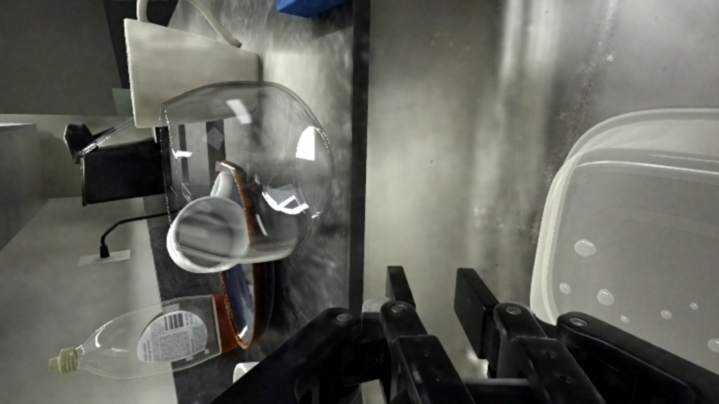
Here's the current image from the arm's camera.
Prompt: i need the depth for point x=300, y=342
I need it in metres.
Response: 0.102 metres

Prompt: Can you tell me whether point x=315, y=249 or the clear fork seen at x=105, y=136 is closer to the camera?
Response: Point x=315, y=249

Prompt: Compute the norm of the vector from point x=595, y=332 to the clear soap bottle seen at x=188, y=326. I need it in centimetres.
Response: 52.2 centimetres

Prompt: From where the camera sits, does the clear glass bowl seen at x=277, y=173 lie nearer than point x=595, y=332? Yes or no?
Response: No

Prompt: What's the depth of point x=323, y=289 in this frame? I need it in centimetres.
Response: 28.6 centimetres

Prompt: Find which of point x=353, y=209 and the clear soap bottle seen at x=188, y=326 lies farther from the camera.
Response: The clear soap bottle seen at x=188, y=326

